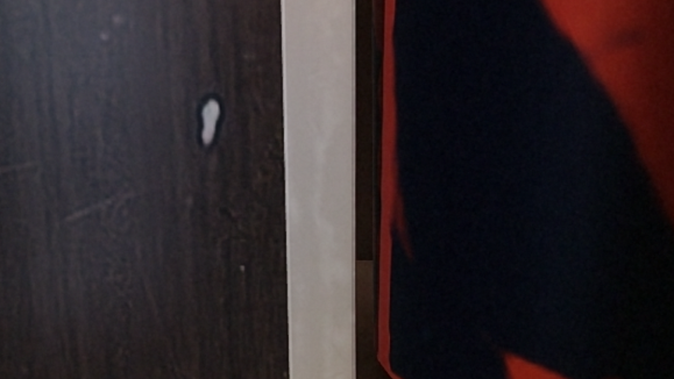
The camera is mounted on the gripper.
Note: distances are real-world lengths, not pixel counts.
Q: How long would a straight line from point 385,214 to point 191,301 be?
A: 96 mm
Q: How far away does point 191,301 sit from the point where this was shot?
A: 148 mm
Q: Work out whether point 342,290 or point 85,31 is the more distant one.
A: point 85,31
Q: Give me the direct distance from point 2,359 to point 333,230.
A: 127 mm
